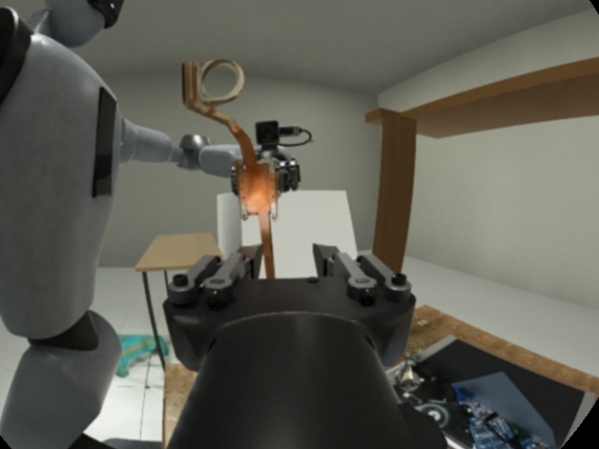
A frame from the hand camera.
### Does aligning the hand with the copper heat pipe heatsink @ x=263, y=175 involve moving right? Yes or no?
no

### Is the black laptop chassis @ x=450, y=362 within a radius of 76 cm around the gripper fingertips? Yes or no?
yes

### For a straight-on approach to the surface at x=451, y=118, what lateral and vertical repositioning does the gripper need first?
right by 28.4 cm, up by 16.4 cm

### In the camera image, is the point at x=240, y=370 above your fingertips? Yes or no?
no

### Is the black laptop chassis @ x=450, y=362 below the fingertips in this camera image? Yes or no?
yes

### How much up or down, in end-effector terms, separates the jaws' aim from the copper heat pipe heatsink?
up by 5.6 cm

